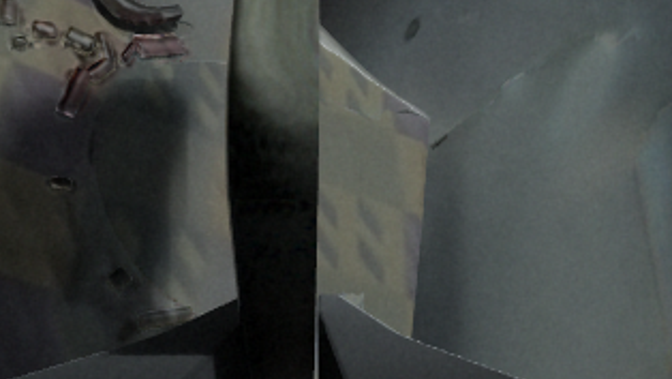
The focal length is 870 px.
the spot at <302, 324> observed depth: 8.6 cm
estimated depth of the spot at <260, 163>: 6.9 cm
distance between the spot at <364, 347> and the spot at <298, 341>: 1.6 cm
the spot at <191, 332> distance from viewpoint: 8.2 cm
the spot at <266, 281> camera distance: 8.0 cm
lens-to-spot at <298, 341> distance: 8.9 cm
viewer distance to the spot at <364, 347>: 7.4 cm
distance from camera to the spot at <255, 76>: 6.9 cm
